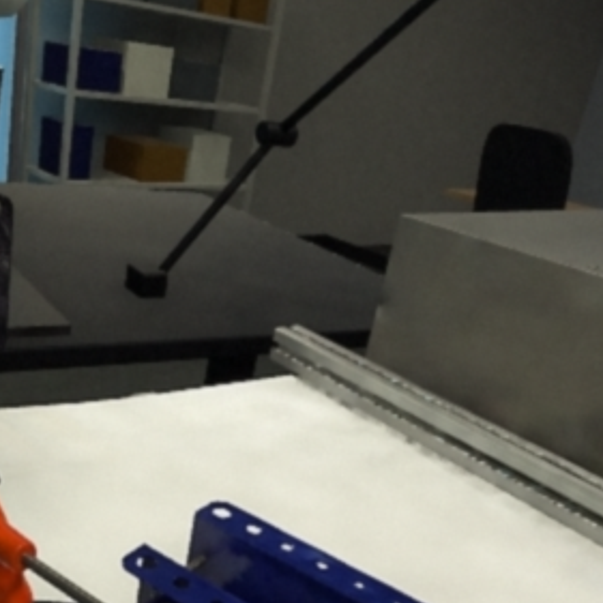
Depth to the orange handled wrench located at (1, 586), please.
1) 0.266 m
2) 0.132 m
1
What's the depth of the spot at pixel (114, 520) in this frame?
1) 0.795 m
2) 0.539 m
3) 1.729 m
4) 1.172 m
2
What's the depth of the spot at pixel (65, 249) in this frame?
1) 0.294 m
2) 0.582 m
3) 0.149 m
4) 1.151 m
4
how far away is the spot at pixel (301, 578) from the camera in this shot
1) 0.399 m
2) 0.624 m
1
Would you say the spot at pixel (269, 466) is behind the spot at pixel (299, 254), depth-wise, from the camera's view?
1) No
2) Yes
1
